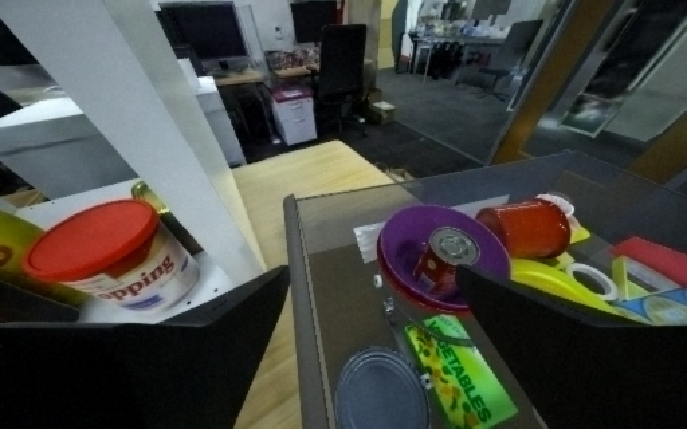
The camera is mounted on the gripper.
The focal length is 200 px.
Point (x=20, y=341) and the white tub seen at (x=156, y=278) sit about 0.235 m from each other.
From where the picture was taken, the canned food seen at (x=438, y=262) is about 0.234 m away.
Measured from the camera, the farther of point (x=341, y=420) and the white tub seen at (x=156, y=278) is the white tub seen at (x=156, y=278).
